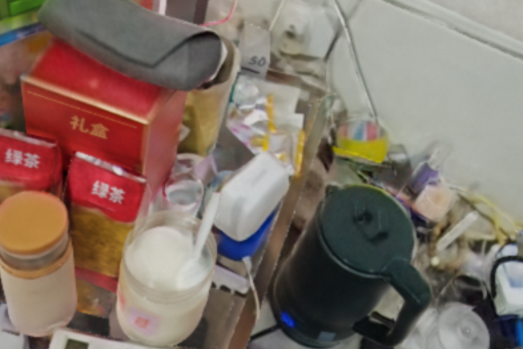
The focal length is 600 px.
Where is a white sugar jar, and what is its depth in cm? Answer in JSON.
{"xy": [161, 304], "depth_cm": 61.2}
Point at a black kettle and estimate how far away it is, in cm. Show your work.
Location: (310, 300)
Endpoints: (296, 242), (426, 309)
Size in pixels = √((426 − 296)² + (309 − 242)²) = 146 px
Real size ≈ 19.9 cm
Distance = focal length × real size / size in pixels = 600 × 19.9 / 146 = 81.8 cm
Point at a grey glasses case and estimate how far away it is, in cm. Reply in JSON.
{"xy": [167, 47], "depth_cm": 57.7}
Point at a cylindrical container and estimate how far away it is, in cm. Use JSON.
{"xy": [41, 299], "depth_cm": 59.8}
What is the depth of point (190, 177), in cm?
72.3
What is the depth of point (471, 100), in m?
0.995
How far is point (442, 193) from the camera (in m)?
0.994
